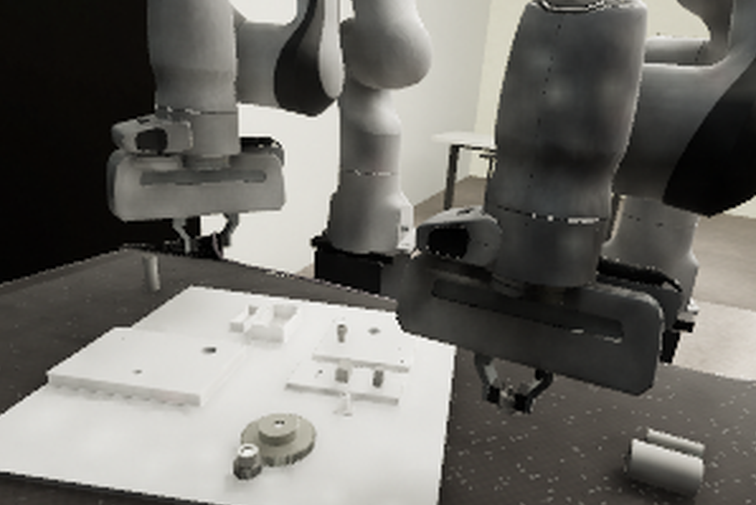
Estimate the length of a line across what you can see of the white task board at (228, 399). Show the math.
Real size ≈ 38.0 cm
Opposite edges: (48, 372), (446, 433)
Size in the image = sqrt((446 - 48)^2 + (433 - 372)^2) = 403 px
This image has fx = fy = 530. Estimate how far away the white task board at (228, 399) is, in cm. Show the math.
Distance = focal length * real size / size in the image = 530 * 38.0 / 403 = 50.0 cm
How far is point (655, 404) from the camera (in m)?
0.595
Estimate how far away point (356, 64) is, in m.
0.848
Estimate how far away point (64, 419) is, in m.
0.461
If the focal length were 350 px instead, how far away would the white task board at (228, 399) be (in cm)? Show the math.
Distance = focal length * real size / size in the image = 350 * 38.0 / 403 = 33.0 cm
